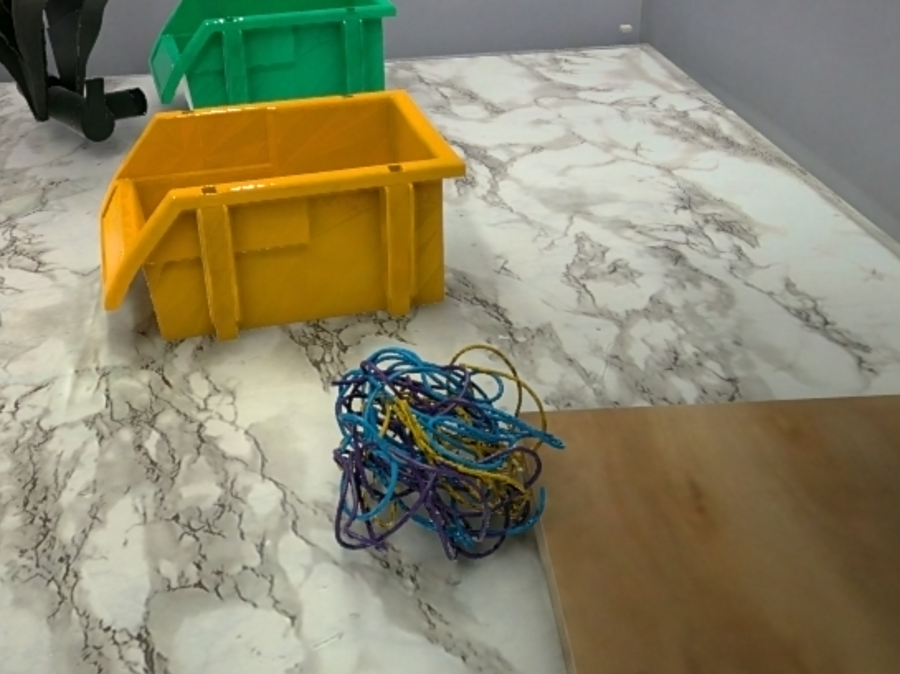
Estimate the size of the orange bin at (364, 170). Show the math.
Real size ≈ 17.8 cm
Edge pixels: (100, 235), (442, 202)
Size in the image = √((442 - 100)² + (235 - 202)²) = 344 px
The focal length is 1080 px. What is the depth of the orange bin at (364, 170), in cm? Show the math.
Depth = focal length · real size / size in the image = 1080 · 17.8 / 344 = 55.9 cm
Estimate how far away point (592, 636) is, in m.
0.34
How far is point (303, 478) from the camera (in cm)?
44.3
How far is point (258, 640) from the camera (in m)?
0.37
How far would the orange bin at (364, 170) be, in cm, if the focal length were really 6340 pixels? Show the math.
Depth = focal length · real size / size in the image = 6340 · 17.8 / 344 = 328.1 cm
